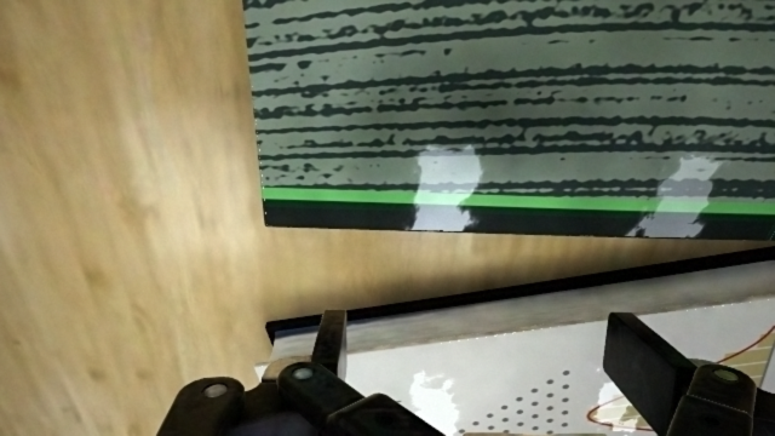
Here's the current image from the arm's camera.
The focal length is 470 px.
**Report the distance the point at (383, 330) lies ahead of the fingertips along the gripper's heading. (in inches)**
1.7

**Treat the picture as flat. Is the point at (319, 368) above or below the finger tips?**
below

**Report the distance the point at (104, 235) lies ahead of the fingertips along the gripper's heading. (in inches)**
1.5

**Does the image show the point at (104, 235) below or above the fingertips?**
above

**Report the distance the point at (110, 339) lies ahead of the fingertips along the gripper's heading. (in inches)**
2.2

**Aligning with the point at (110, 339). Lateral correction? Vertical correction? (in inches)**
left 6.4; down 1.4

